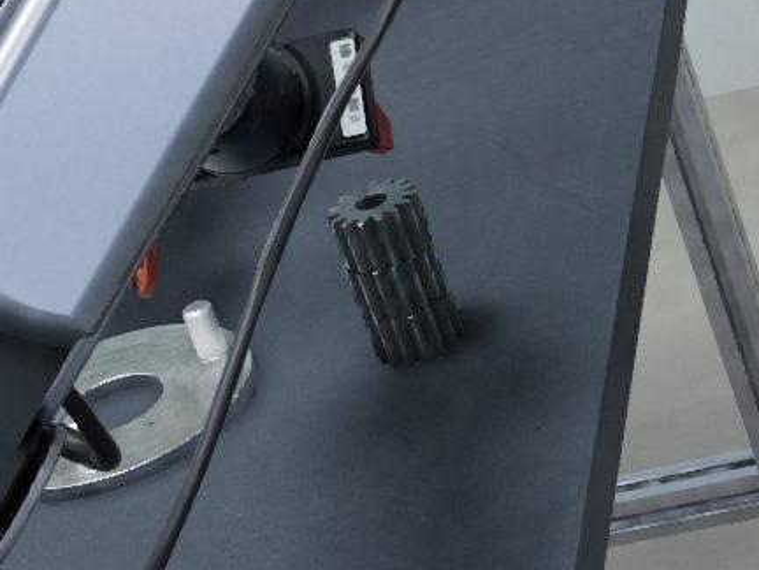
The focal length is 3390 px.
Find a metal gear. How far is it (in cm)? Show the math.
Position in the image: (394, 338)
Edge pixels: (374, 349), (458, 311)
Span in the image = sqrt((458 - 374)**2 + (349 - 311)**2) = 92 px
True span ~ 4.2 cm
Depth = focal length * true span / span in the image = 3390 * 4.2 / 92 = 154.8 cm
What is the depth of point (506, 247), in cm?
162.7
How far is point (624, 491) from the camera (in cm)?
263.4
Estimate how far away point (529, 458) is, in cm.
144.4
